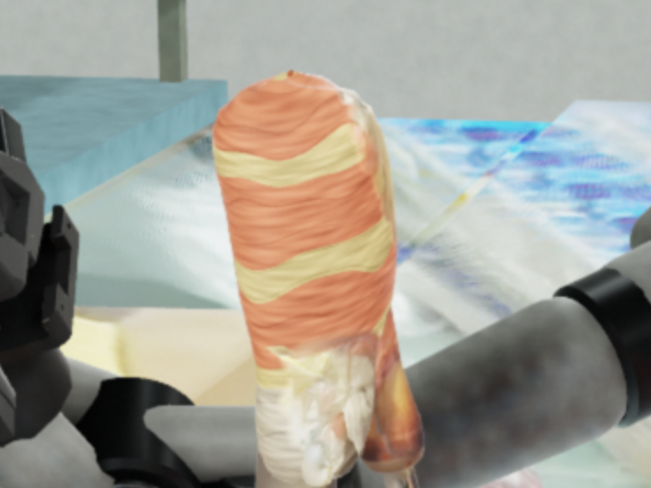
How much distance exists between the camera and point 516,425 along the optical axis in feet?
3.307

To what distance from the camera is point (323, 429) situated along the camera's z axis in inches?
32.12

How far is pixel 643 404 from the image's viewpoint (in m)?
1.034

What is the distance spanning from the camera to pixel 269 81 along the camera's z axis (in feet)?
2.673

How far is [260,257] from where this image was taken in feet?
2.661

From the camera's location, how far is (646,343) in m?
1.026

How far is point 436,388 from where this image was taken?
1.004 metres

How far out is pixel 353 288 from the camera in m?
0.822

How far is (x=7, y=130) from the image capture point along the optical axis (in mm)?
988
